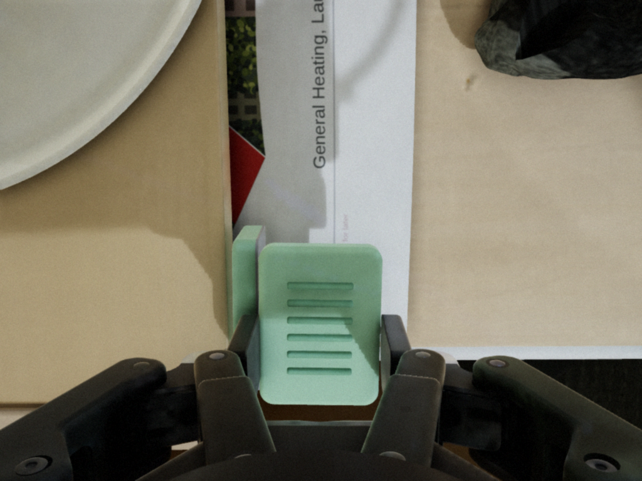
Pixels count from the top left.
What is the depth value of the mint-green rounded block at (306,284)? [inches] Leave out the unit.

7

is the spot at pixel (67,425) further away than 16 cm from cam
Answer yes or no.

no

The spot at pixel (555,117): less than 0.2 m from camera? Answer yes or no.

no

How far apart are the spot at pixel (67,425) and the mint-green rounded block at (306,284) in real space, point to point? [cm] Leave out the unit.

9

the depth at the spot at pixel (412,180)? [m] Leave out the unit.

0.24

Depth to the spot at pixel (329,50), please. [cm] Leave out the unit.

23

